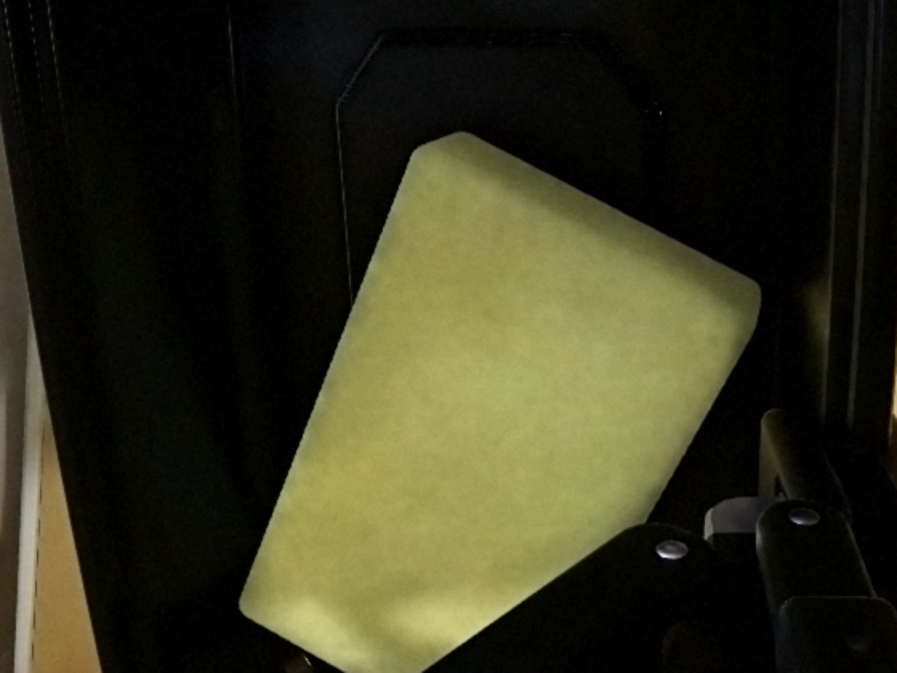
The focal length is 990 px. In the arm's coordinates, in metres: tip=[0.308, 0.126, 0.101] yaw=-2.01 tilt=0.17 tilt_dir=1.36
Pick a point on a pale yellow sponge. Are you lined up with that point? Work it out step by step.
Pale yellow sponge: pixel (524, 459)
Going straight down, the gripper lands at: (815, 266)
Offset right in the picture ~ -0.054 m
Offset up in the picture ~ -0.005 m
Picture right, in the arm's axes = (cos(yaw), sin(yaw)) = (cos(-2.01), sin(-2.01)) = (-0.425, -0.905)
Picture up, in the arm's axes = (-sin(yaw), cos(yaw)) = (0.905, -0.425)
Move = offset right * picture right + offset up * picture up = -0.054 * (-0.425, -0.905) + (-0.005) * (0.905, -0.425) = (0.018, 0.051) m
Target = tip + move = (0.308, 0.126) + (0.018, 0.051) = (0.326, 0.177) m
Distance to move = sqrt(0.018**2 + 0.051**2) = 0.054 m
Lined up (within 0.02 m)? 0.054 >= 0.02, so no
